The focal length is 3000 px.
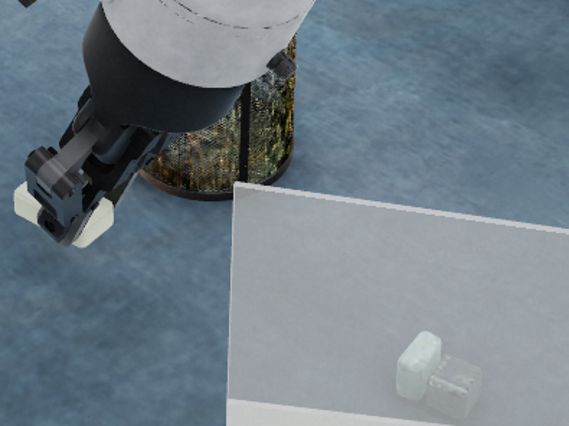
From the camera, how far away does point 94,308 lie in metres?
1.462

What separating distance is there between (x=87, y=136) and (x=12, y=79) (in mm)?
254

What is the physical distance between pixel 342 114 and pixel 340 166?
0.135ft

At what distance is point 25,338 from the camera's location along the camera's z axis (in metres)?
1.446

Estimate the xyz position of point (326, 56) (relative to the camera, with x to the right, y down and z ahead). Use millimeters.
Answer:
(22, -84, 1609)

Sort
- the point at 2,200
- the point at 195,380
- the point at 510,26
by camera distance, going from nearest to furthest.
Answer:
the point at 195,380 < the point at 2,200 < the point at 510,26

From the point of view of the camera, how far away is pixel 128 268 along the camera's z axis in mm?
1484

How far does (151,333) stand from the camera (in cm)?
145.0

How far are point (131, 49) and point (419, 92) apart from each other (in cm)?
32.8

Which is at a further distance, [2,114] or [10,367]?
[2,114]

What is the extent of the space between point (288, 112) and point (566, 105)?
16.0 cm

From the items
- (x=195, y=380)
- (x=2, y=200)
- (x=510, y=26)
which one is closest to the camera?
(x=195, y=380)

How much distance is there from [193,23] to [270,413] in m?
0.174

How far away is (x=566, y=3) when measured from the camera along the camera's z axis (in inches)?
64.79

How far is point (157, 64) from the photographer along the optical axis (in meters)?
1.287

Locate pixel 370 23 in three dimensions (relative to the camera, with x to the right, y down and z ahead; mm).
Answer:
(47, -103, 1630)

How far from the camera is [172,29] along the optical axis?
126.8 centimetres

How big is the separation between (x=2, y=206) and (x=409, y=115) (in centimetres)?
22.1

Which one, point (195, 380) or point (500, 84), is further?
point (500, 84)

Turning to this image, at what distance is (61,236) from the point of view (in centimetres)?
142.9

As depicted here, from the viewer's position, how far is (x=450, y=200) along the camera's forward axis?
60.01 inches

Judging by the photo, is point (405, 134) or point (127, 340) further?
point (405, 134)

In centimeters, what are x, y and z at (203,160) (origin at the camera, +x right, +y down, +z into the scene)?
(-4.0, -2.6, 150.4)
